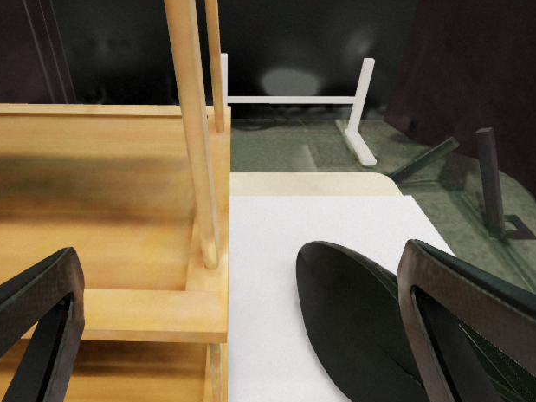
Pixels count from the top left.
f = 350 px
In gripper coordinates, how is point (400, 372) offset from the fingertips? Answer in millimetres. Just the number. Use signs: + is right and down and forward. 131, 189, 78
I need to line up with point (18, 225). How far sideways? Answer in millimetres. Just the number. Count right as positive. -121
How far would my fingertips travel in a straight line to get to point (35, 236)? Answer in millimetres. Just the number. 147
how far forward must the claw go to be level with point (18, 225)
Answer in millimetres. Just the number. 90
